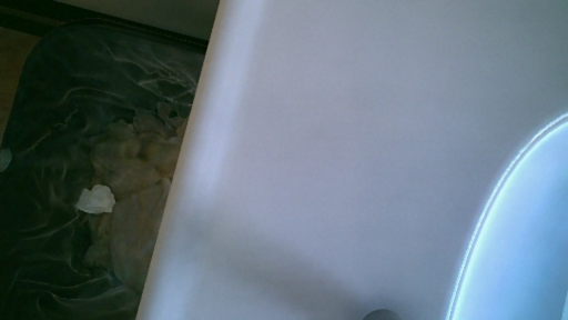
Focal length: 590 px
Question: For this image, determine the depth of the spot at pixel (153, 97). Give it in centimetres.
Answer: around 92.4 centimetres

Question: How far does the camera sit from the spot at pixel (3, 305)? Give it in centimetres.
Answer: around 66.1 centimetres

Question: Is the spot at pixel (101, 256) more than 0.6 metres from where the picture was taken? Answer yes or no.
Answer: yes

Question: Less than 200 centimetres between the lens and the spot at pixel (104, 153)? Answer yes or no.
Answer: yes

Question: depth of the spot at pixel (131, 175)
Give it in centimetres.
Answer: around 82.4 centimetres

